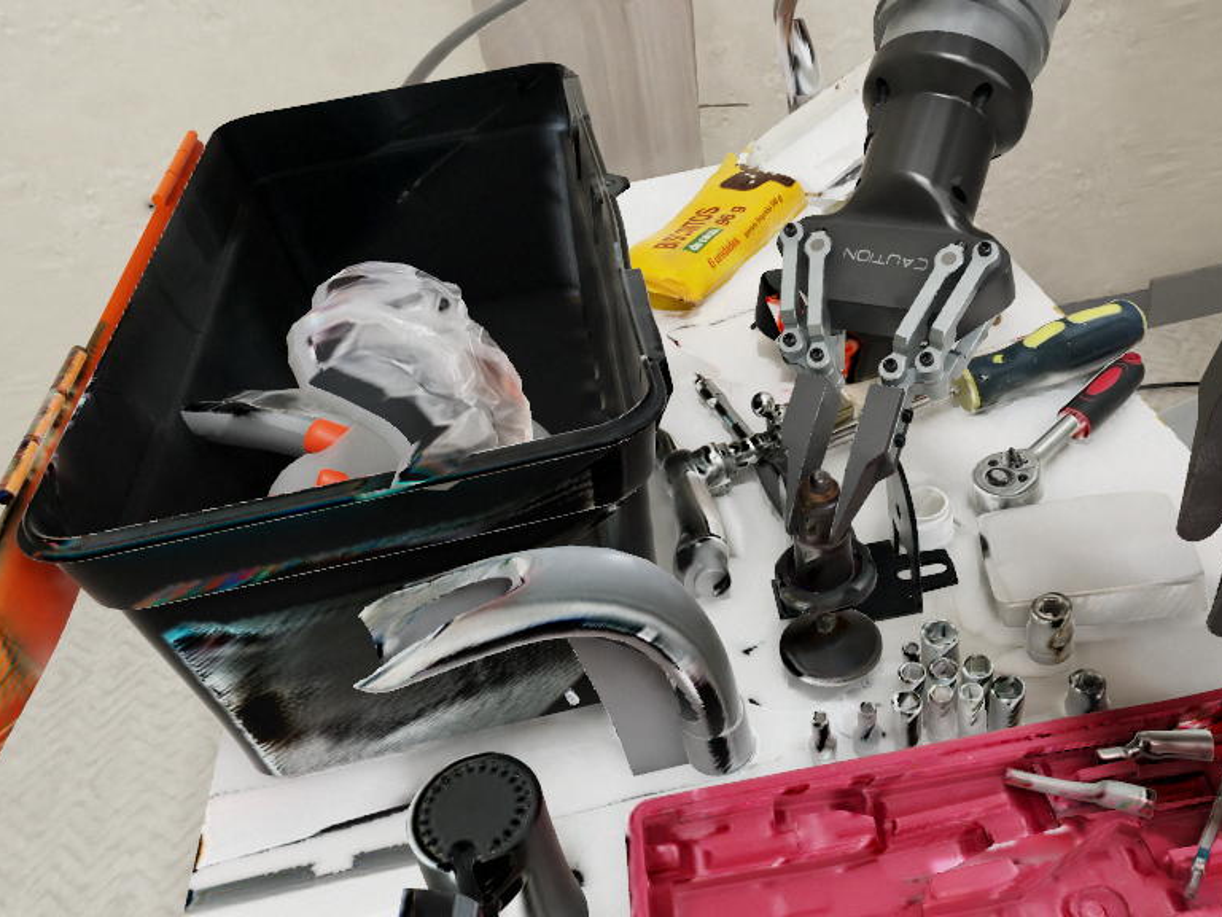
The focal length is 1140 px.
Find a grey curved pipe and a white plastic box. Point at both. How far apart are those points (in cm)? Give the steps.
Grey curved pipe: at (610, 615), depth: about 37.0 cm
White plastic box: at (1111, 585), depth: about 46.4 cm
Gap across the image: about 19.3 cm
Depth gap = 46.4 - 37.0 = 9.4 cm
Total distance = sqrt(gap across the image^2 + depth gap^2) = sqrt(19.3^2 + 9.4^2) = 21.5 cm
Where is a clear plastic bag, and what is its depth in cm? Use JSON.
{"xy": [368, 322], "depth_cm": 36.6}
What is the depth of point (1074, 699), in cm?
42.4
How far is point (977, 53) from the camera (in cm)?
43.7
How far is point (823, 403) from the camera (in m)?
0.424
